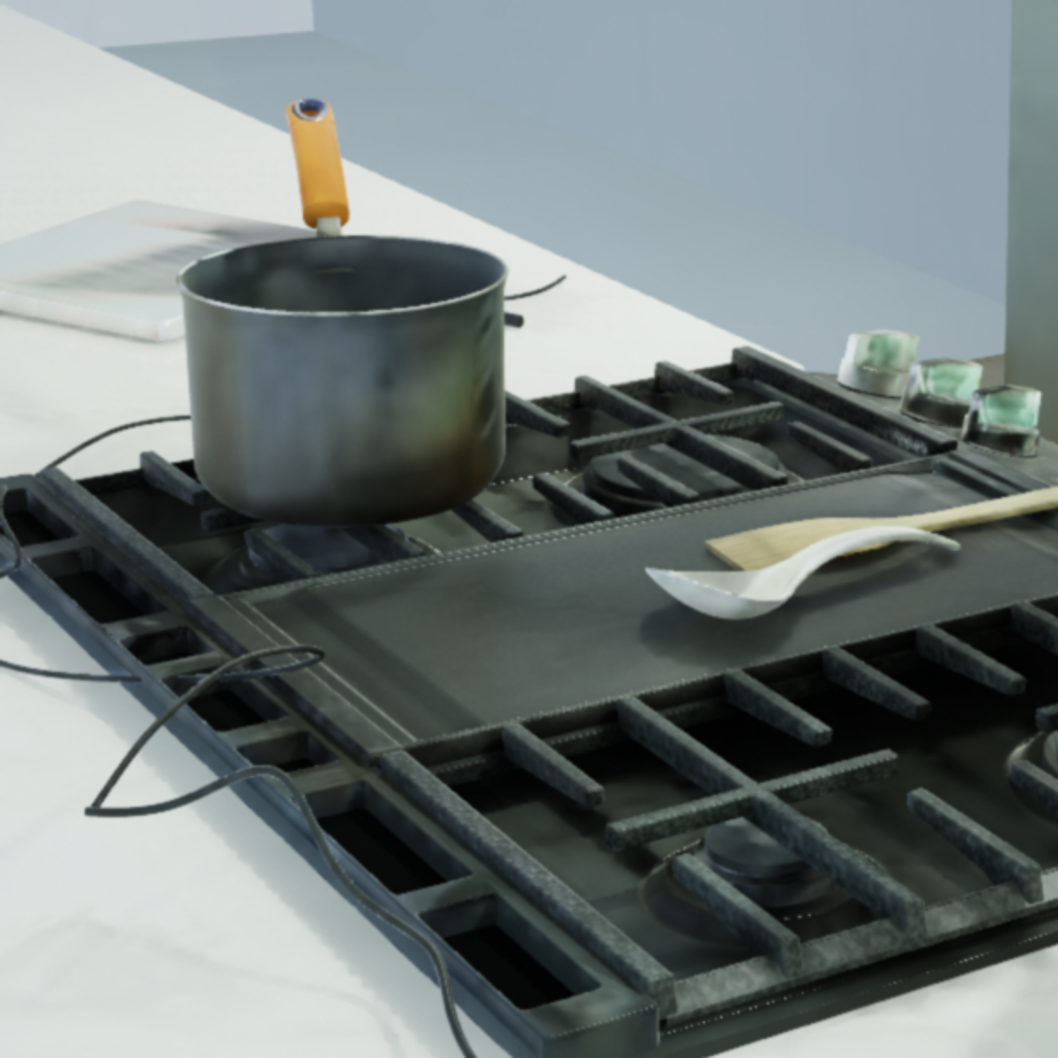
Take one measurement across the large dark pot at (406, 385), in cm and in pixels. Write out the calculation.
Physical size: about 17.7 cm
Opposite edges: (183, 310), (503, 316)
Apparent size = sqrt((503 - 183)^2 + (316 - 310)^2) = 320 px
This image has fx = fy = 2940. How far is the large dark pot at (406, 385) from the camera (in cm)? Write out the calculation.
Distance from the camera = focal length * physical size / apparent size = 2940 * 17.7 / 320 = 162.6 cm
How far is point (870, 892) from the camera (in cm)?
124.9
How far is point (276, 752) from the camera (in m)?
1.400
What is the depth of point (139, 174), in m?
2.601
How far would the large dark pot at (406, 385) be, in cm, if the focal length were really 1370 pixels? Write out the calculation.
Distance from the camera = focal length * physical size / apparent size = 1370 * 17.7 / 320 = 75.8 cm
